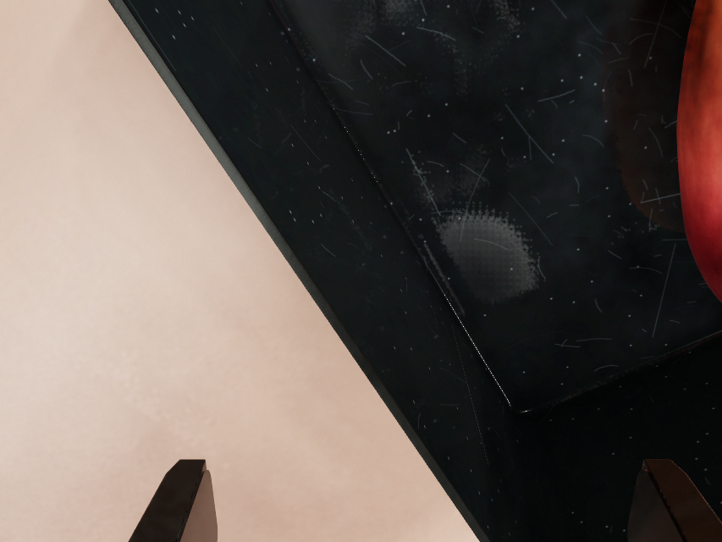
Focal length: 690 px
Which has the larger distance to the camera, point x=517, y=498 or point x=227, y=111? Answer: point x=517, y=498
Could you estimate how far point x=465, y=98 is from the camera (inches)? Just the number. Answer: 8.4
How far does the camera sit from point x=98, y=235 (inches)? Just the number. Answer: 9.6
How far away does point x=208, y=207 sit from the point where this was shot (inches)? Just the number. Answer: 9.4
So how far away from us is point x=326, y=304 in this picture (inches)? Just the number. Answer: 5.5
